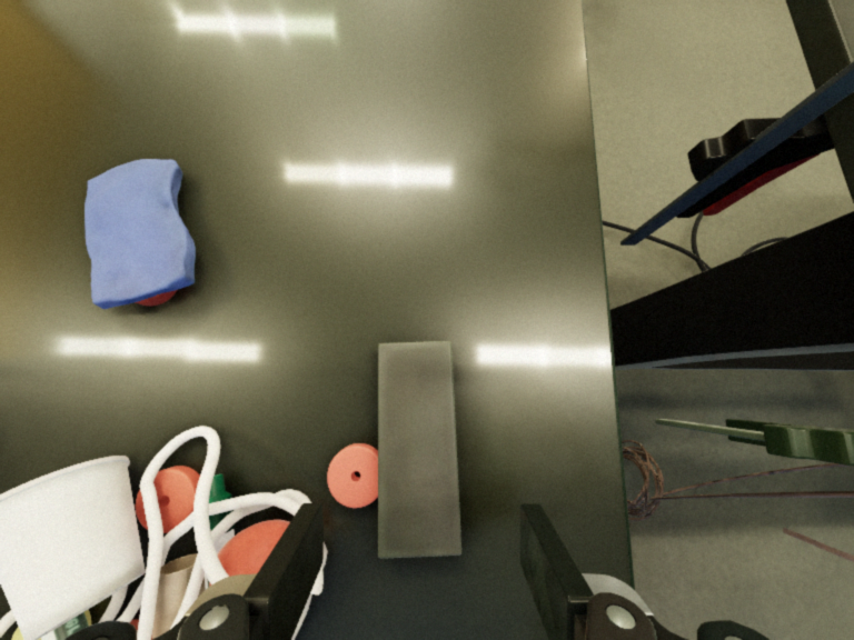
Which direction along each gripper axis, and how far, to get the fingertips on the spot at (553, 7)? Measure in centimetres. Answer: Right: 12 centimetres, then up: 36 centimetres, then forward: 19 centimetres.
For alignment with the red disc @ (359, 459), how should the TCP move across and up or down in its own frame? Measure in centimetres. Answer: Left: 4 centimetres, then down: 2 centimetres.
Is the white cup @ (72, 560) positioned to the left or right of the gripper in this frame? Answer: Left.
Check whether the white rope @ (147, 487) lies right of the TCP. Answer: Nope.
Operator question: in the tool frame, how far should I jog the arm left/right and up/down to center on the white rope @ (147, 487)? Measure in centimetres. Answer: Left: 16 centimetres, then down: 3 centimetres.
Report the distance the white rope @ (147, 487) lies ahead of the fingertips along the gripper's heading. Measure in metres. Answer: 0.07 metres.
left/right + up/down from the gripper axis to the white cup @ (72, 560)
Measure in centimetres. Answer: Left: 17 centimetres, then down: 5 centimetres.
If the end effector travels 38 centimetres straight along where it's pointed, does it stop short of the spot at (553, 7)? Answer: Nope.
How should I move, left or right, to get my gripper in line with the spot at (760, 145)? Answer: Right.
